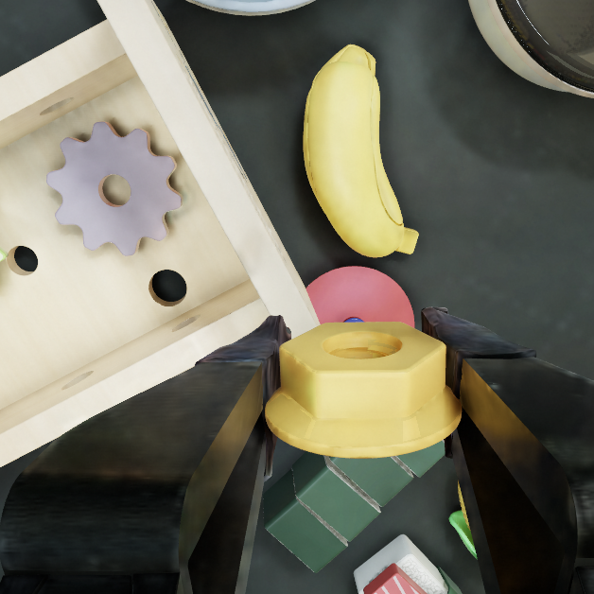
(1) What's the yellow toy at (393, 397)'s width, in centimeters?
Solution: Roughly 3.0 cm.
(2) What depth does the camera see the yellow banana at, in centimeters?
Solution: Roughly 30.5 cm.
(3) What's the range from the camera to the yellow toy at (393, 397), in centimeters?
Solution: Roughly 11.6 cm.
